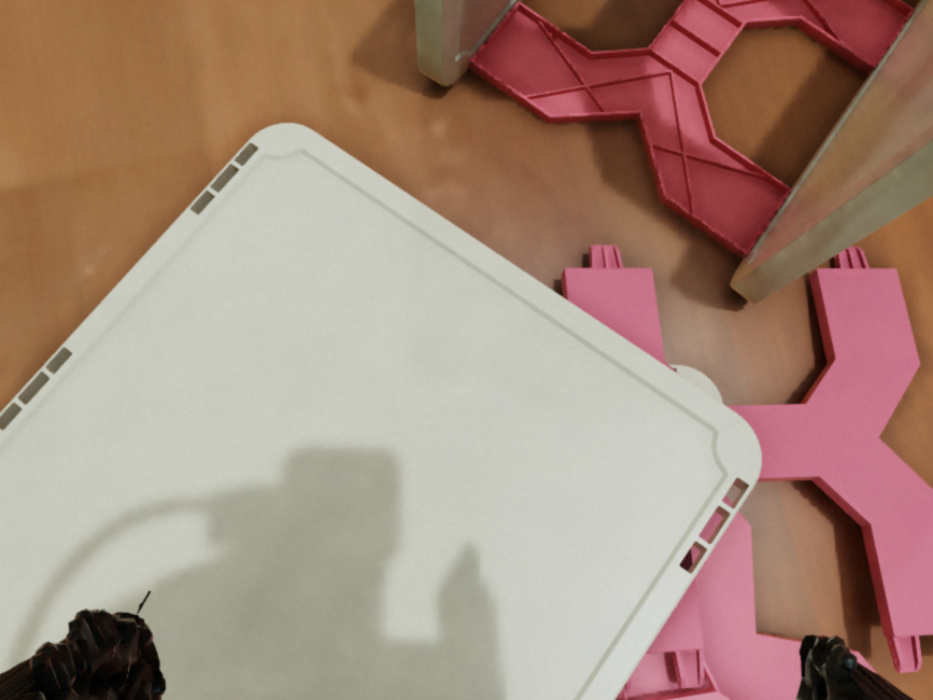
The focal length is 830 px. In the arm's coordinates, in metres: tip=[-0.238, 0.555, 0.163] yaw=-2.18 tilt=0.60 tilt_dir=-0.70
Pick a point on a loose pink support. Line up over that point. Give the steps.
Loose pink support: at (893, 525)
Going straight down, the gripper lands at: (448, 549)
Gap right in the picture ≈ 0.188 m
Gap up in the picture ≈ 0.018 m
Picture right, in the arm's axes = (cos(yaw), sin(yaw)) = (cos(-2.18), sin(-2.18)) = (-0.572, -0.820)
Picture up, in the arm's axes = (-sin(yaw), cos(yaw)) = (0.820, -0.572)
Move = gap right × picture right + gap up × picture up = 0.188 × (-0.572, -0.820) + 0.018 × (0.820, -0.572) = (-0.093, -0.164) m
Goal = tip + move = (-0.238, 0.555) + (-0.093, -0.164) = (-0.331, 0.391) m
Length of the move = √((-0.093)² + (-0.164)²) = 0.189 m
Lined up to begin with (within 0.02 m)? 0.189 ≥ 0.02, so no
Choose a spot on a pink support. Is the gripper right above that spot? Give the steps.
Pink support: at (516, 63)
Going straight down, the gripper lands at: (448, 549)
Gap right in the picture ≈ 0.021 m
Gap up in the picture ≈ 0.233 m
Picture right, in the arm's axes = (cos(yaw), sin(yaw)) = (cos(-2.18), sin(-2.18)) = (-0.572, -0.820)
Picture up, in the arm's axes = (-sin(yaw), cos(yaw)) = (0.820, -0.572)
Move = gap right × picture right + gap up × picture up = 0.021 × (-0.572, -0.820) + 0.233 × (0.820, -0.572) = (0.179, -0.150) m
Goal = tip + move = (-0.238, 0.555) + (0.179, -0.150) = (-0.059, 0.405) m
Length of the move = √(0.179² + (-0.150)²) = 0.234 m
Lined up (within 0.02 m)? 0.234 ≥ 0.02, so no
